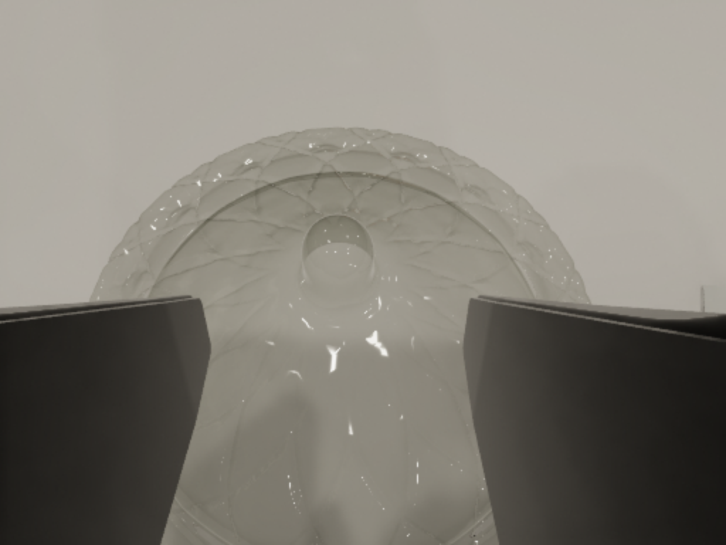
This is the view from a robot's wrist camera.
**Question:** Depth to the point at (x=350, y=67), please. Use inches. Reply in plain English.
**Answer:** The point at (x=350, y=67) sits 8.6 inches from the camera.

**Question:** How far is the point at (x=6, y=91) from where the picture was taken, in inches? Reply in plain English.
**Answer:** The depth of the point at (x=6, y=91) is 8.4 inches.

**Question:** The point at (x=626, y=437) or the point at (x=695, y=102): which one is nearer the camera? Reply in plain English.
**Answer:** Comparing how far the point at (x=626, y=437) and the point at (x=695, y=102) are from the camera, the nearer is the point at (x=626, y=437).

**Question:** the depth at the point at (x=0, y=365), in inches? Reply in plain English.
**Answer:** The camera is separated from the point at (x=0, y=365) by 2.0 inches.

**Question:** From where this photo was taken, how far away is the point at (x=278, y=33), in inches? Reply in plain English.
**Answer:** The point at (x=278, y=33) is at a depth of 8.9 inches.

